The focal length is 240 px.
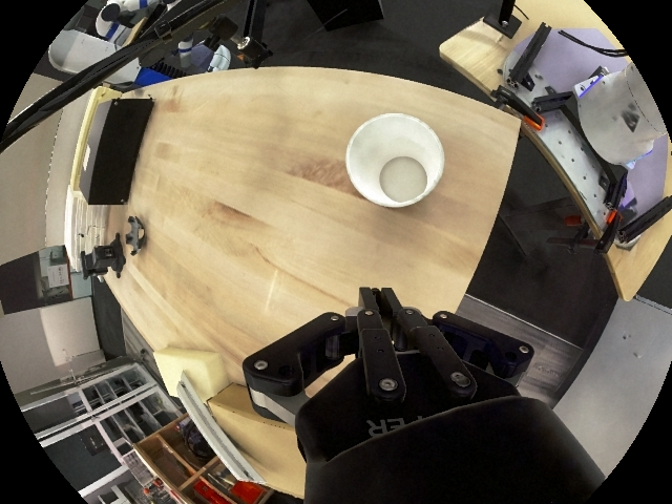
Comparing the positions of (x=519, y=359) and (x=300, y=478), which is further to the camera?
(x=300, y=478)

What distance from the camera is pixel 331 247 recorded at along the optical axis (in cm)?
34.1

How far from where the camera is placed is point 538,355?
0.918 meters

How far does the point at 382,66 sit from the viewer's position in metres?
1.084

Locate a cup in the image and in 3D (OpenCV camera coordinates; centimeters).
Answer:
(414, 167), at (9.8, -10.6, 28.3)

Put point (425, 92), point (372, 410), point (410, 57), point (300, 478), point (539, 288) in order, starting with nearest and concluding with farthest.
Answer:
1. point (372, 410)
2. point (425, 92)
3. point (300, 478)
4. point (539, 288)
5. point (410, 57)

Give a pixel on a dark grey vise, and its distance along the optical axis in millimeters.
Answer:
(92, 259), 520 millimeters

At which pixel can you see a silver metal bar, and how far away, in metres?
(200, 408), 0.373 metres

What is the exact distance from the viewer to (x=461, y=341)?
0.374 ft

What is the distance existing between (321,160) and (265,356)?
30.4 cm

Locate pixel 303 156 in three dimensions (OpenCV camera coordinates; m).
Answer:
(-0.048, -0.143, 0.344)

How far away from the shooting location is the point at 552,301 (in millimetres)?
886

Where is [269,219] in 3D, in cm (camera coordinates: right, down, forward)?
(-10.6, -5.1, 37.3)

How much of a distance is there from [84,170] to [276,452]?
971 mm

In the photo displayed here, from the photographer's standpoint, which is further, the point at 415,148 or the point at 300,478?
the point at 300,478

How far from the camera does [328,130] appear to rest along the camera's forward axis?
1.075 feet

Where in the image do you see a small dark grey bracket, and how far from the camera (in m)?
[132,221], 0.521 m

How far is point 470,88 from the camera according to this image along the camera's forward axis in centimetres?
93.8

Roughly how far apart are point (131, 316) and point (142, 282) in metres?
0.209

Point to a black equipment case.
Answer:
(111, 166)

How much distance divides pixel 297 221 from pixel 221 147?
231 millimetres

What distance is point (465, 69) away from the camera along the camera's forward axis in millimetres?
328
